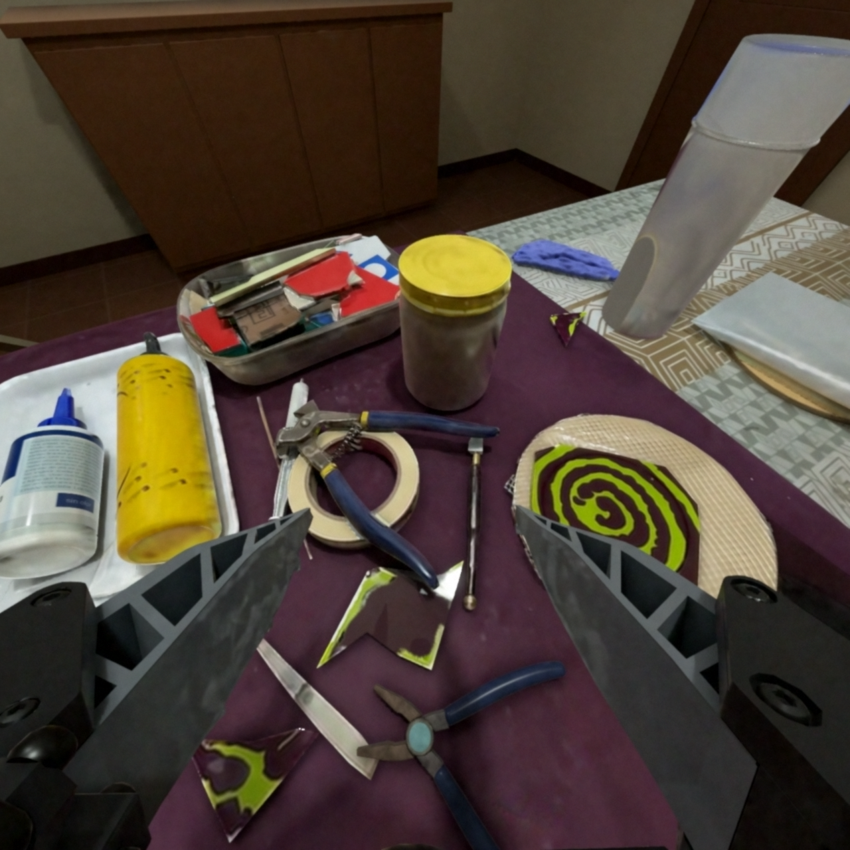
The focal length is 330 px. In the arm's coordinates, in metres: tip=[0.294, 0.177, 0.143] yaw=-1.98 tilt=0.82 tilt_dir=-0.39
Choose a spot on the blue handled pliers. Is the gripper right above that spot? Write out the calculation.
Blue handled pliers: pixel (476, 830)
Spot straight below the gripper: (417, 587)
Gap right in the image ~ 0.031 m
Gap up in the image ~ -0.119 m
Image right, in the arm's axes = (cos(yaw), sin(yaw)) = (cos(-1.98), sin(-1.98)) = (-0.398, -0.917)
Image up, in the arm's axes = (-sin(yaw), cos(yaw)) = (0.917, -0.398)
Move = gap right * image right + gap up * image up = 0.031 * (-0.398, -0.917) + (-0.119) * (0.917, -0.398) = (-0.121, 0.019) m
New position = tip + move = (0.294, 0.177) + (-0.121, 0.019) = (0.173, 0.196) m
Distance to move = sqrt((-0.121)**2 + 0.019**2) = 0.122 m
Lined up (within 0.02 m)? 0.122 >= 0.02, so no
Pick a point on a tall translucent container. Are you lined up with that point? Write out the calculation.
Tall translucent container: pixel (713, 211)
Spot straight below the gripper: (417, 587)
Gap right in the image ~ 0.269 m
Gap up in the image ~ 0.284 m
Image right, in the arm's axes = (cos(yaw), sin(yaw)) = (cos(-1.98), sin(-1.98)) = (-0.398, -0.917)
Image up, in the arm's axes = (-sin(yaw), cos(yaw)) = (0.917, -0.398)
Move = gap right * image right + gap up * image up = 0.269 * (-0.398, -0.917) + 0.284 * (0.917, -0.398) = (0.153, -0.360) m
New position = tip + move = (0.294, 0.177) + (0.153, -0.360) = (0.447, -0.183) m
Distance to move = sqrt(0.153**2 + (-0.360)**2) = 0.391 m
Lined up (within 0.02 m)? 0.391 >= 0.02, so no
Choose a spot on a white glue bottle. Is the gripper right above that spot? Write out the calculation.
White glue bottle: pixel (61, 461)
Spot straight below the gripper: (417, 587)
Gap right in the image ~ -0.273 m
Gap up in the image ~ 0.085 m
Image right, in the arm's axes = (cos(yaw), sin(yaw)) = (cos(-1.98), sin(-1.98)) = (-0.398, -0.917)
Image up, in the arm's axes = (-sin(yaw), cos(yaw)) = (0.917, -0.398)
Move = gap right * image right + gap up * image up = -0.273 * (-0.398, -0.917) + 0.085 * (0.917, -0.398) = (0.187, 0.217) m
New position = tip + move = (0.294, 0.177) + (0.187, 0.217) = (0.481, 0.394) m
Distance to move = sqrt(0.187**2 + 0.217**2) = 0.286 m
Lined up (within 0.02 m)? 0.286 >= 0.02, so no
